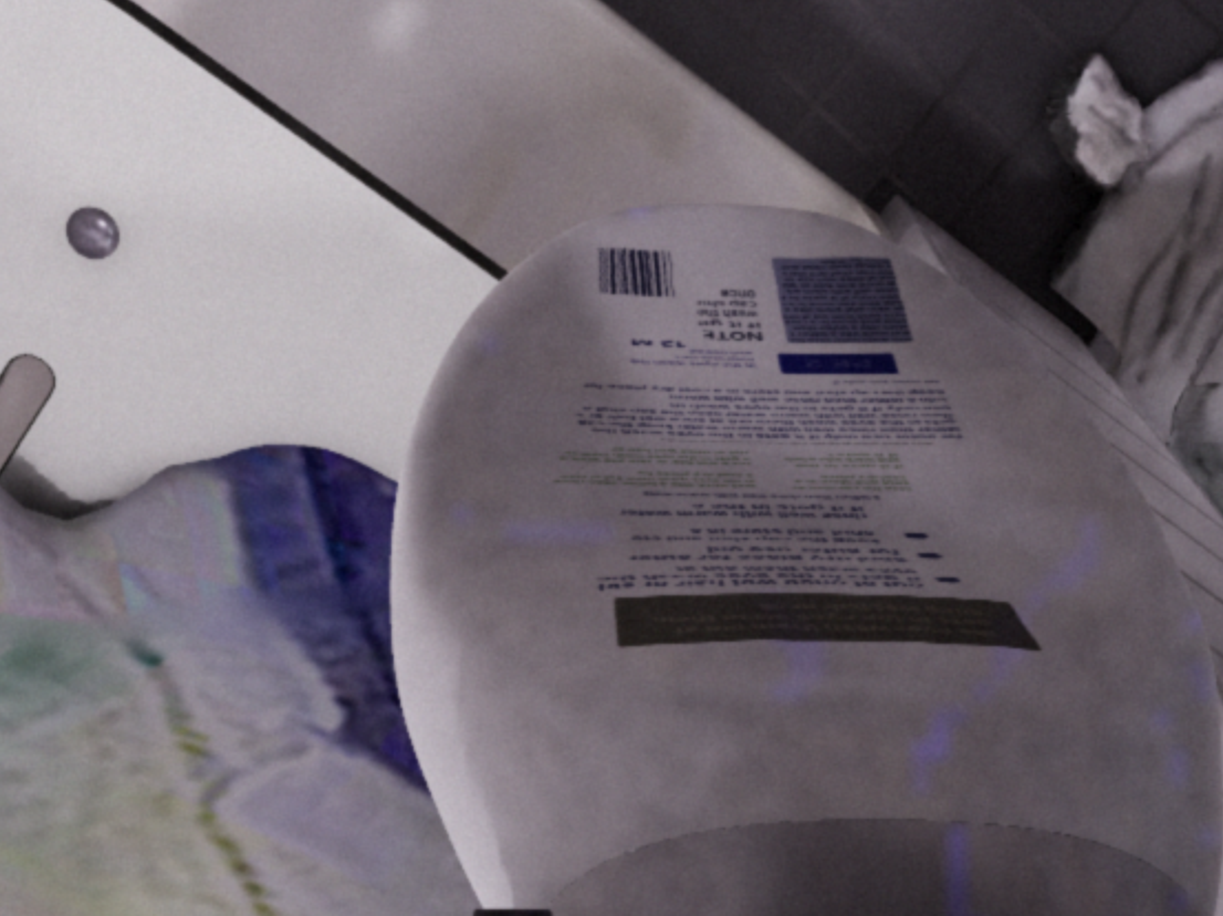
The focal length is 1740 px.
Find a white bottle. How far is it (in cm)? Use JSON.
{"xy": [675, 613], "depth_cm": 19.8}
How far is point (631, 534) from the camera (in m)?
0.230
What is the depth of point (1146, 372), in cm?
95.3
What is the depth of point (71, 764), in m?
0.498
